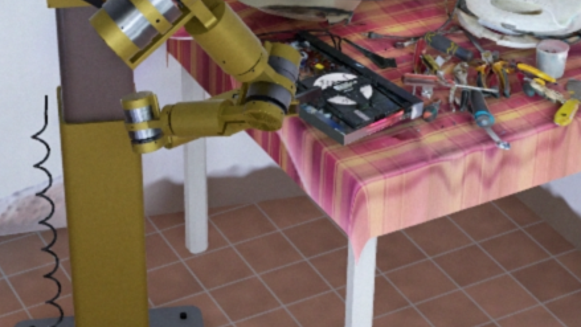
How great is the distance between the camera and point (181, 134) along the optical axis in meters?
2.858

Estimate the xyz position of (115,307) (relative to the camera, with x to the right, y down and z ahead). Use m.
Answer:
(-0.372, 0.308, 3.372)

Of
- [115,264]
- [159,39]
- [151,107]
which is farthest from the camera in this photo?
[115,264]

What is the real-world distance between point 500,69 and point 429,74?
148 mm

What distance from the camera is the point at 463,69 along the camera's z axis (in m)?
3.352

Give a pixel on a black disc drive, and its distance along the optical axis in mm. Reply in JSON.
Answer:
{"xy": [346, 86], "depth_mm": 3205}

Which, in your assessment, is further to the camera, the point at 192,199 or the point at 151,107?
the point at 192,199

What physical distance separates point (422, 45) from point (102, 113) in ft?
2.412

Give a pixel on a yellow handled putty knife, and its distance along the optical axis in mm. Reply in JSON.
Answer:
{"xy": [579, 92], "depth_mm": 3296}

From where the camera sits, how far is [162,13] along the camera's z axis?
2.544 metres

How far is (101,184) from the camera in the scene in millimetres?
3194

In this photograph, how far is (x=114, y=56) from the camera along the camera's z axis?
3.048m

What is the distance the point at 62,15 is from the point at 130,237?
1.755 feet

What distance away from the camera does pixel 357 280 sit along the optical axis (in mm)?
3203

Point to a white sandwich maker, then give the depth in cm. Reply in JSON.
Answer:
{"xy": [502, 15], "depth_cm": 338.7}

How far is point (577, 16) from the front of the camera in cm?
337.1

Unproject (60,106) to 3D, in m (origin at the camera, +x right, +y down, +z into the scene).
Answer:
(-0.461, -0.114, 3.162)

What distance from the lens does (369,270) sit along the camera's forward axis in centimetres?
319.8

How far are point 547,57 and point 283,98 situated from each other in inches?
30.50

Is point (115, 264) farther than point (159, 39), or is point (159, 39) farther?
point (115, 264)
